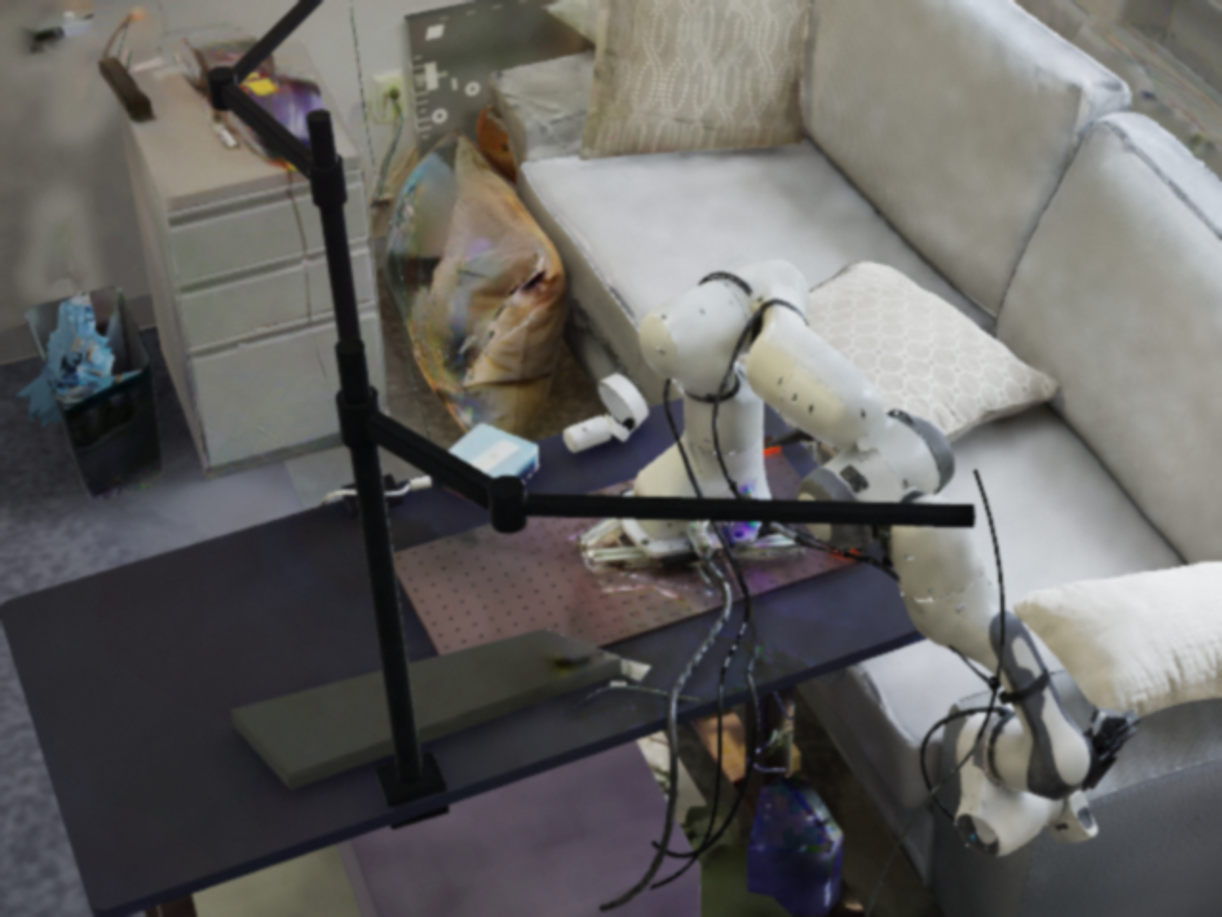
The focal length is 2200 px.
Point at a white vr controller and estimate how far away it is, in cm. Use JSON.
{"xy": [617, 394], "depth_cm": 333.3}
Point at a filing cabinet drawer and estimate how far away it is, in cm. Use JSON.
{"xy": [228, 243], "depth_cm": 416.0}
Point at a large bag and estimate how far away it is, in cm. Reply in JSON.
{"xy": [464, 312], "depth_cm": 439.4}
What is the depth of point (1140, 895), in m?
3.33
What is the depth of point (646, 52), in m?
4.47
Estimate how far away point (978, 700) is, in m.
3.28
